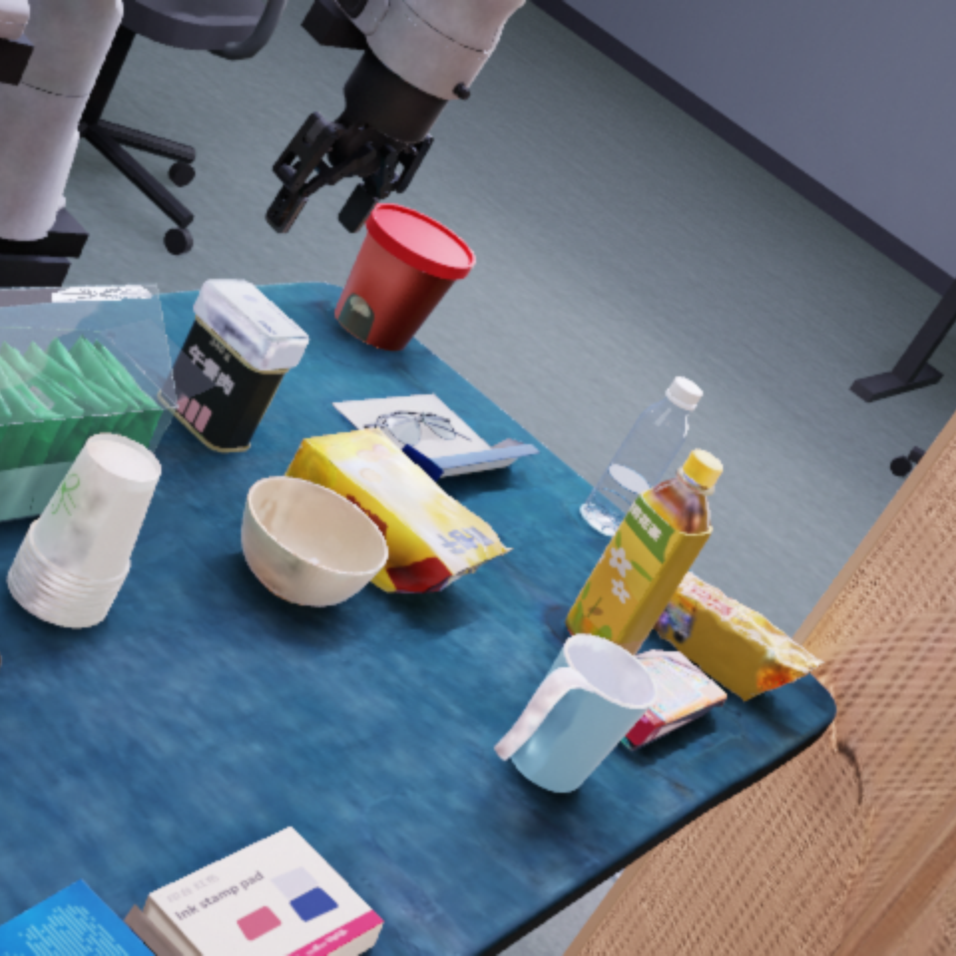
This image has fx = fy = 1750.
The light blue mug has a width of 0.4 feet.
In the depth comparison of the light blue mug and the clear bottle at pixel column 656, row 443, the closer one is the light blue mug.
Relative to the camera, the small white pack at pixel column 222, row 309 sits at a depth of 4.8 feet.
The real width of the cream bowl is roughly 0.4 feet.
